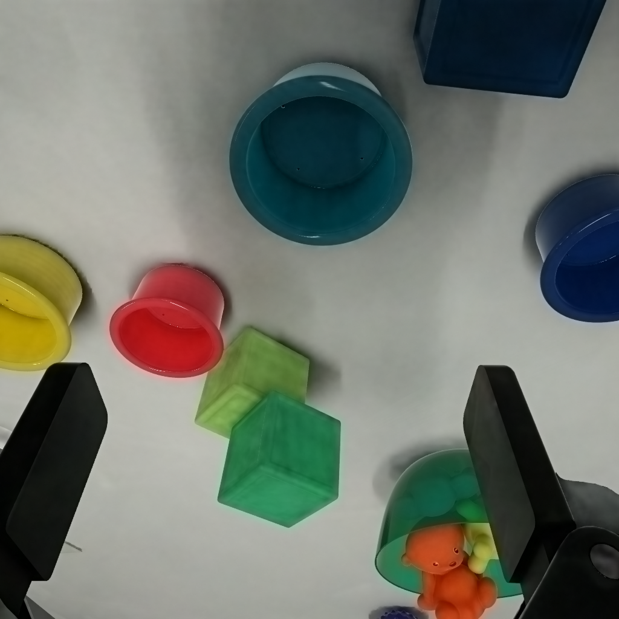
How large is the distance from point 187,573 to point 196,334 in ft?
1.54

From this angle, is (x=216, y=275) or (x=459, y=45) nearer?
(x=459, y=45)

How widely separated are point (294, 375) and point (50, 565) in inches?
10.56

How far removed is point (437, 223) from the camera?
0.983 feet

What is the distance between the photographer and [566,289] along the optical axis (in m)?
0.29

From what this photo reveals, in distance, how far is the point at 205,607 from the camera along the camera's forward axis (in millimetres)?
772

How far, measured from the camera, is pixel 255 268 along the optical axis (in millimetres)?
330

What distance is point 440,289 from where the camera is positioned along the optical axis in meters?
0.33

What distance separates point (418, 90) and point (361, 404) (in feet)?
0.81

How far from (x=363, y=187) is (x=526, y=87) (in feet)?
0.31

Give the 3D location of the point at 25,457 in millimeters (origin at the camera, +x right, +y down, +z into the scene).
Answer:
(-51, 26, 93)

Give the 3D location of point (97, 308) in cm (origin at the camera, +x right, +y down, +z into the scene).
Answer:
(-14.8, -0.1, 36.3)

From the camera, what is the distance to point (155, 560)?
66.1 cm

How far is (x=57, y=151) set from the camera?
28.4 cm

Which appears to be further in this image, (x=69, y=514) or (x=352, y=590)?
(x=352, y=590)

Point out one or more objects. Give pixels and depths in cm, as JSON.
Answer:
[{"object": "red cup", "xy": [166, 316], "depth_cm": 35.6}, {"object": "teal cup", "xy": [335, 119], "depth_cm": 25.6}, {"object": "green cube", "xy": [289, 486], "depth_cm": 29.9}]

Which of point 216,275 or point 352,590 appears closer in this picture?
point 216,275

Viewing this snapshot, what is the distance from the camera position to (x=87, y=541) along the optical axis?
63.6 cm
